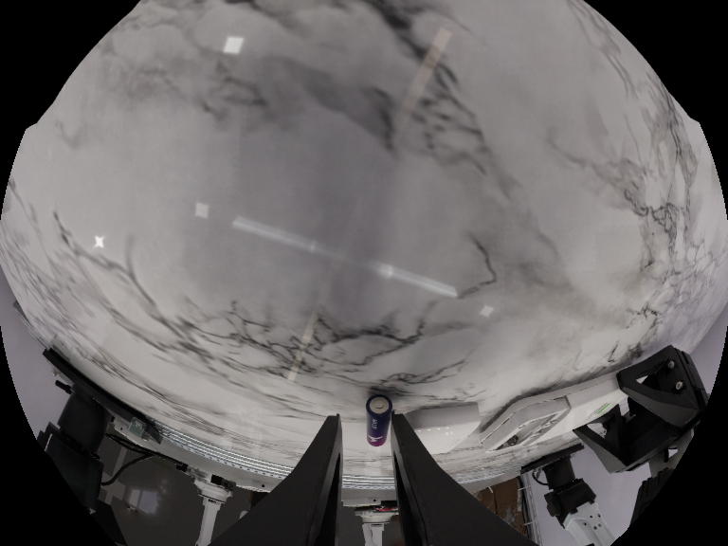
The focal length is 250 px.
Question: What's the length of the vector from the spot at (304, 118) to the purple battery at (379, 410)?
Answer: about 9.3 centimetres

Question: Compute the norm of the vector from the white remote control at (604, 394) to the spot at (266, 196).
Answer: about 19.3 centimetres

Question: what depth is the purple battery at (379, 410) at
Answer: about 8.5 centimetres

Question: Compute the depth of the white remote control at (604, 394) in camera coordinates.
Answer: about 9.1 centimetres

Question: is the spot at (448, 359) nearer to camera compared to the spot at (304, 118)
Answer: nope

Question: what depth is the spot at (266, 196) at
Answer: about 4.8 centimetres

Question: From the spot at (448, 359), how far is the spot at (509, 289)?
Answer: about 3.2 centimetres

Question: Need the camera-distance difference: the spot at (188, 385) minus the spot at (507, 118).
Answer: about 6.2 centimetres

